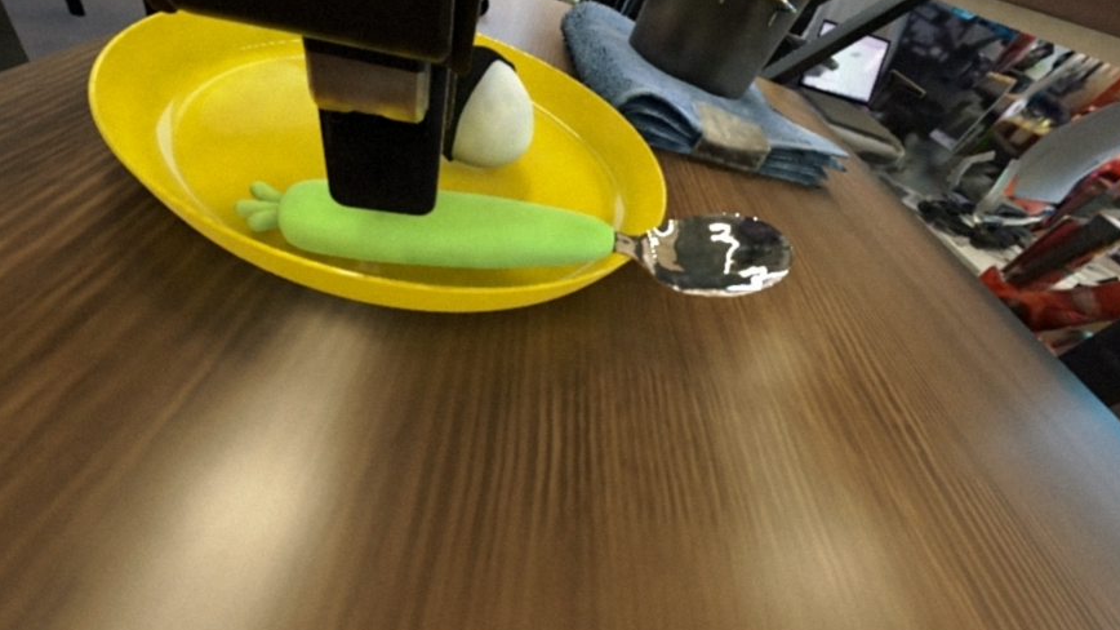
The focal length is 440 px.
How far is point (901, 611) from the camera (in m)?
0.102
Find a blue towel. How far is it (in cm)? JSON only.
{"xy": [663, 114], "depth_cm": 23.8}
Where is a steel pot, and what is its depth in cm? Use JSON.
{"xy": [702, 39], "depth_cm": 25.6}
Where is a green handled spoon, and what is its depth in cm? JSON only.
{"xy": [703, 264], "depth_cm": 13.7}
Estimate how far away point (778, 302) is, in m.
0.178
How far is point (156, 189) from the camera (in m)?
0.093
